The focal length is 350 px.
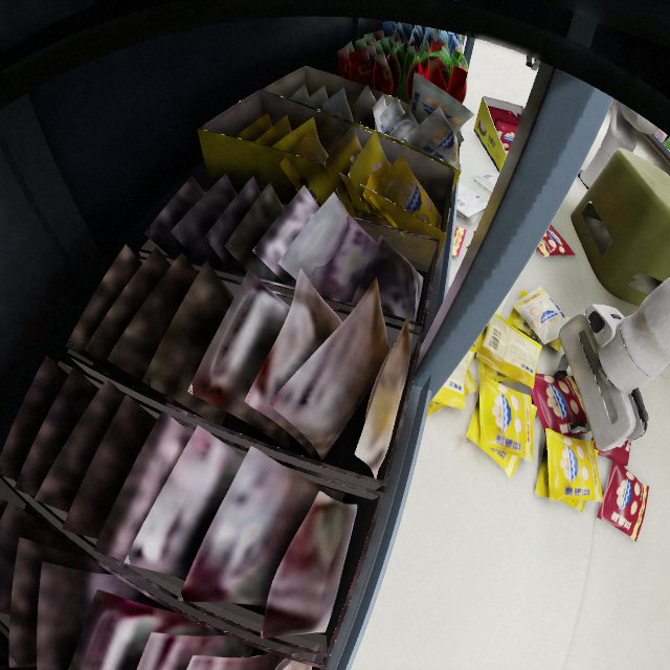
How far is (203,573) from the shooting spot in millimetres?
159

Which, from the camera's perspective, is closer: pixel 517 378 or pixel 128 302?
pixel 128 302

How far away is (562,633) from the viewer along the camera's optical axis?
0.930ft

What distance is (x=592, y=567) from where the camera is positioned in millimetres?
334

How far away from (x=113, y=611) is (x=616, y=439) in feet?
1.78

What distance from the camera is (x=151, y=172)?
41.2 cm

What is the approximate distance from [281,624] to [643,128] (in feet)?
4.17

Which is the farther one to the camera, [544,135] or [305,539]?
[305,539]

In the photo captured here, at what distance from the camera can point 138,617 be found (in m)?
0.14

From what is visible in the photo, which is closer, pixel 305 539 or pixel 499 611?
pixel 305 539

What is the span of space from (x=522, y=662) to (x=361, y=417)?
43.3cm

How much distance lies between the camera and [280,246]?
307mm

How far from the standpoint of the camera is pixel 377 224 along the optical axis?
35.4cm

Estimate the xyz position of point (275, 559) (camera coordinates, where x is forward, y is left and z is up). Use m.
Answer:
(0.187, 0.037, -0.142)

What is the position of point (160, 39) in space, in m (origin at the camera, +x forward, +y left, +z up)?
(0.301, 0.230, 0.391)

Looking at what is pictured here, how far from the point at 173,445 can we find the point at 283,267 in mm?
173

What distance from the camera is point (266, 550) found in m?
0.18
